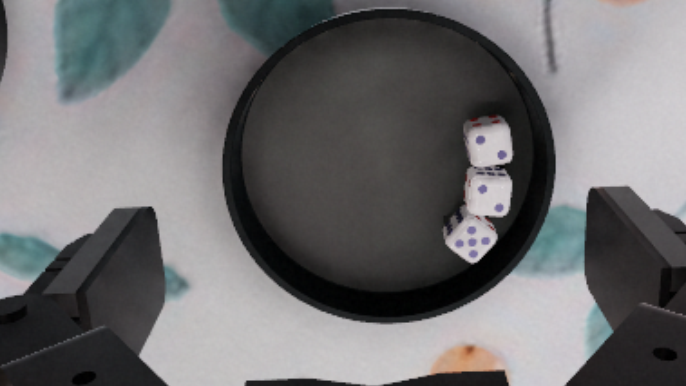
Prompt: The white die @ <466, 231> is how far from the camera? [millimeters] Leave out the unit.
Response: 192

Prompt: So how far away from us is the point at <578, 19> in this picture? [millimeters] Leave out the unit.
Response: 185

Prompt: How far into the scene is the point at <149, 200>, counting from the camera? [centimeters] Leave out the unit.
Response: 21

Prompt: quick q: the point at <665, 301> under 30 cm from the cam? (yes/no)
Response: yes

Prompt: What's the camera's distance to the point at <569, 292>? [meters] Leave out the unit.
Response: 0.21

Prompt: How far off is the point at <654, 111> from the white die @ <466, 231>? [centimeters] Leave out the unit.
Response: 6

